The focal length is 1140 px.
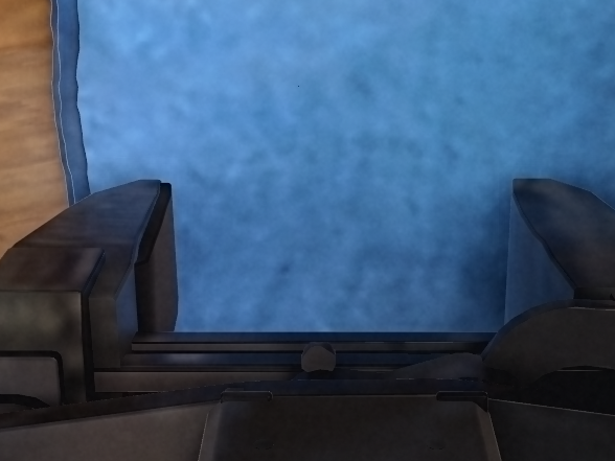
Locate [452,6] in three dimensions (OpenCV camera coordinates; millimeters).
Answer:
(22, -34, 172)

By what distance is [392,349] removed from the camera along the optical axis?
14.1 cm

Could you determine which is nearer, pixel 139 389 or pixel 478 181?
pixel 139 389

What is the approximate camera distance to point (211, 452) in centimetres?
10.8

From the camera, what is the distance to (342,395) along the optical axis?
117 millimetres

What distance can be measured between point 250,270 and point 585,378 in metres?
0.068

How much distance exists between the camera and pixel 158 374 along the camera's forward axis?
0.446 feet

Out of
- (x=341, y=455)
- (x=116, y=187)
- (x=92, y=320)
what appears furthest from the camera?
(x=116, y=187)

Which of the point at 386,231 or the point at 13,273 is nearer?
the point at 13,273

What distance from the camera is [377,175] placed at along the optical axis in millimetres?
181

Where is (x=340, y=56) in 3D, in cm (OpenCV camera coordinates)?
(0.5, -2.7, 17.5)

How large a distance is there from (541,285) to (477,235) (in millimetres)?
37

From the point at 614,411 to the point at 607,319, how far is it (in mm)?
11

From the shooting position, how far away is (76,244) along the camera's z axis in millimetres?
147

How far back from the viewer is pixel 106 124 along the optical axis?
17.9 centimetres

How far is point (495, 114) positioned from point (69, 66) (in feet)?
0.217

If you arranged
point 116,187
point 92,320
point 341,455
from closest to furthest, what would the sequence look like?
point 341,455 → point 92,320 → point 116,187

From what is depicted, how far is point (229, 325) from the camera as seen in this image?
0.626 feet

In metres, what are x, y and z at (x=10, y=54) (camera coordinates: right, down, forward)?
(-0.047, -0.028, 0.184)

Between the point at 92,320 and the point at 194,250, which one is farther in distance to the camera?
the point at 194,250

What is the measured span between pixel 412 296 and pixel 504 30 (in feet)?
0.151

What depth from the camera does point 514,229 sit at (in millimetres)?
166

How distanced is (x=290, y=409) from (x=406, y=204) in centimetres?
7.4
